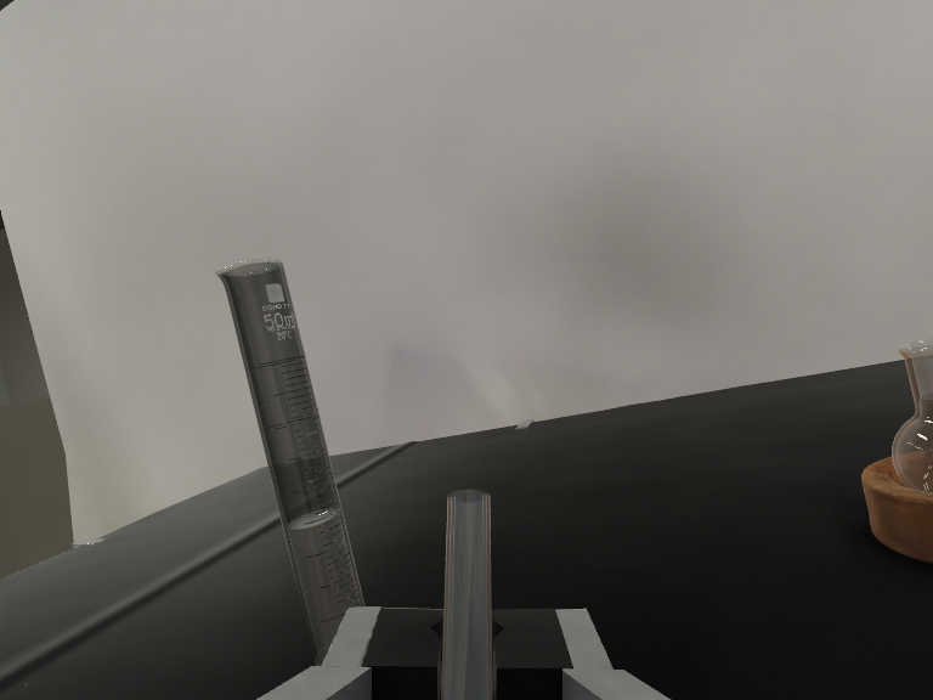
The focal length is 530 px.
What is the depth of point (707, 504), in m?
0.36
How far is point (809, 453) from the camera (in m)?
0.41
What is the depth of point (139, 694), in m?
0.28
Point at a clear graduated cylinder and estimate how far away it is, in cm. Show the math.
Position in the image: (311, 531)
Opposite edges: (268, 466), (327, 451)
Apparent span = √((327 − 268)² + (466 − 451)²) = 61 px
Physical span ≈ 2.5 cm
Depth = focal length × physical span ÷ apparent span = 530 × 2.5 ÷ 61 = 21.7 cm
